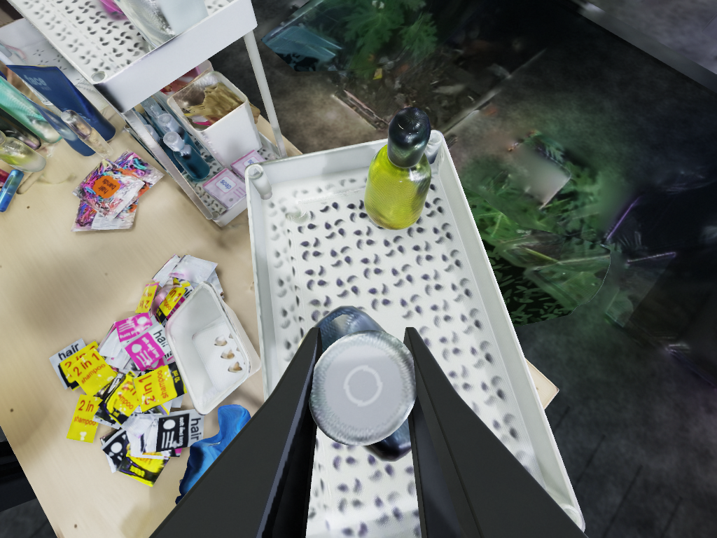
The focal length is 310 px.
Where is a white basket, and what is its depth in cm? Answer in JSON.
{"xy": [213, 113], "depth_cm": 50.0}
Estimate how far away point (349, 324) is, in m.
0.13
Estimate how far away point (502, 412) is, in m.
0.21
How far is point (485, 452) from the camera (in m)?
0.06
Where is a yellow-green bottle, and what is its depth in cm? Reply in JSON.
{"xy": [399, 206], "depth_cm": 22.3}
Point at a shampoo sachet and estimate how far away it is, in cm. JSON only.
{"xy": [152, 468], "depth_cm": 41.5}
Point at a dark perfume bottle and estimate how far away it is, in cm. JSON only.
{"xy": [381, 390], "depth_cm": 9.2}
